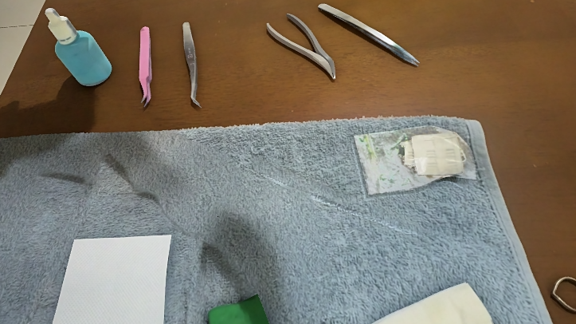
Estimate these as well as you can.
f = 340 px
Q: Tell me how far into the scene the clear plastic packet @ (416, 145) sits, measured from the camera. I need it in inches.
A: 9.5 inches
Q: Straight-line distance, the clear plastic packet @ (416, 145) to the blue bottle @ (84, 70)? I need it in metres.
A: 0.293 metres
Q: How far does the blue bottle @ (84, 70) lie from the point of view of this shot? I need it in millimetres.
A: 316 millimetres
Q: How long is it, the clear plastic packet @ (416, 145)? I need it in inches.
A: 2.9 inches
